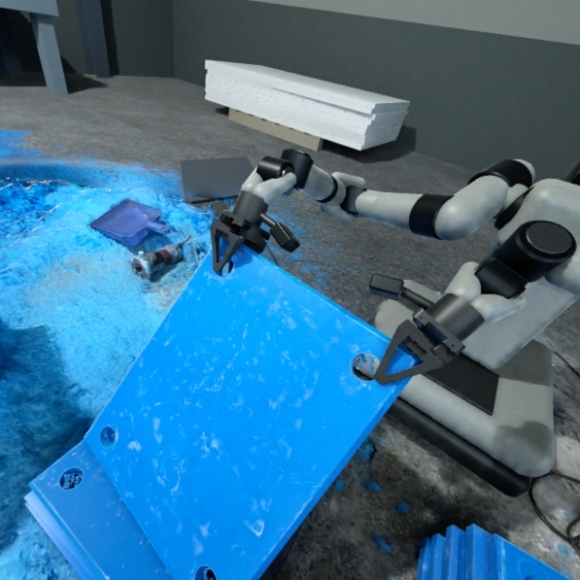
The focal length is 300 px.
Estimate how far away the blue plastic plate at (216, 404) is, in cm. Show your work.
Real size ≈ 48.6 cm
Edges: (144, 533), (324, 296)
Apparent size = √((324 − 144)² + (533 − 296)²) = 298 px
Depth = focal length × real size / apparent size = 300 × 48.6 / 298 = 48.9 cm
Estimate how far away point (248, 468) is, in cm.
45.1
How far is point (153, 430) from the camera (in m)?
0.534
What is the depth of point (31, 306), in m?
0.950
